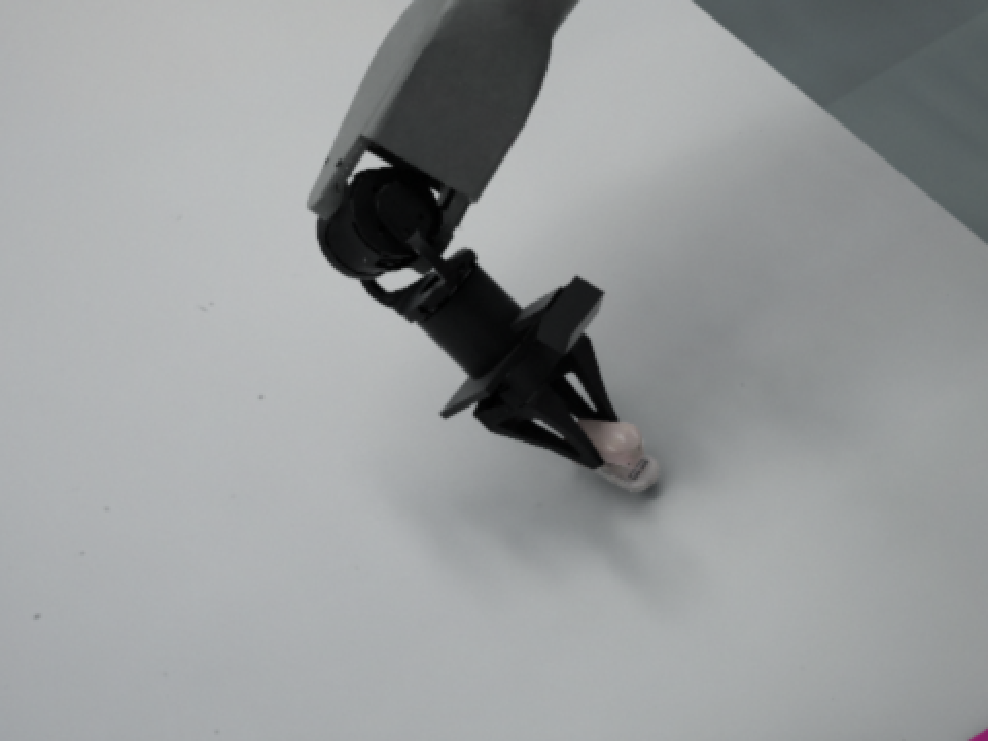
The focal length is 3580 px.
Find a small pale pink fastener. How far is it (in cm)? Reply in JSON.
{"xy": [630, 460], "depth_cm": 238.2}
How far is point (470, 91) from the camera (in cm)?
232.8
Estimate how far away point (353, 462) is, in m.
2.48
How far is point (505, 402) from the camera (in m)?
2.37
